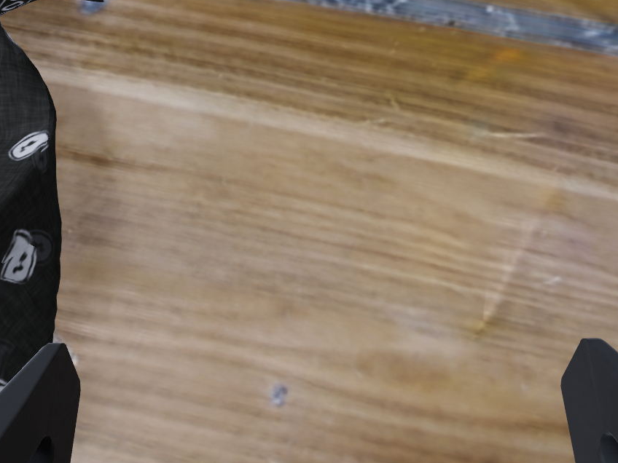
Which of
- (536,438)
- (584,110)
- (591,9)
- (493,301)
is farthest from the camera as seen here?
(591,9)

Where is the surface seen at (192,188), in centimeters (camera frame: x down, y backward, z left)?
(-1.9, -28.2, 5.3)

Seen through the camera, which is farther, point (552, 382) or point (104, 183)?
point (104, 183)

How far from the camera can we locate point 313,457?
241mm

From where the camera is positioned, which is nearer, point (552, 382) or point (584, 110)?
point (552, 382)

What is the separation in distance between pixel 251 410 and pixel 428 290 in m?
0.089

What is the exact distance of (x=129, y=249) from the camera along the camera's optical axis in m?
0.269

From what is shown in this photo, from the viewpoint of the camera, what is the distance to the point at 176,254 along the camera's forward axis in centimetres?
26.9

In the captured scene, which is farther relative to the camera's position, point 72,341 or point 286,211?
point 286,211

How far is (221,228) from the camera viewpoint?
0.275 meters

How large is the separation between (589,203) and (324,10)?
16.1 cm

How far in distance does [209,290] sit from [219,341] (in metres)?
0.023

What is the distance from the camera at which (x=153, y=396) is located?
246 mm

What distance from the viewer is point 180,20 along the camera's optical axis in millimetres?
318

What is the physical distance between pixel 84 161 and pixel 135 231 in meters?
0.044

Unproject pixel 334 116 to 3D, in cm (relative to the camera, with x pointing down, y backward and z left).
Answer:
(-5.5, -29.9, -1.2)

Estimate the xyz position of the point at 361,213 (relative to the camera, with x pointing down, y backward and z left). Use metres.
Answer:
(-0.008, -0.280, -0.023)

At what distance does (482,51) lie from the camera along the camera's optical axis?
1.042 feet

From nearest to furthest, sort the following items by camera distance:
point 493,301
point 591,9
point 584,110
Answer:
point 493,301
point 584,110
point 591,9

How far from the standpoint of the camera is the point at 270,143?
0.292 meters

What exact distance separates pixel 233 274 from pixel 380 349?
2.70 inches

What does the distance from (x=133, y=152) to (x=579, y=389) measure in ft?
0.748

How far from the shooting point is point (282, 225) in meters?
0.277
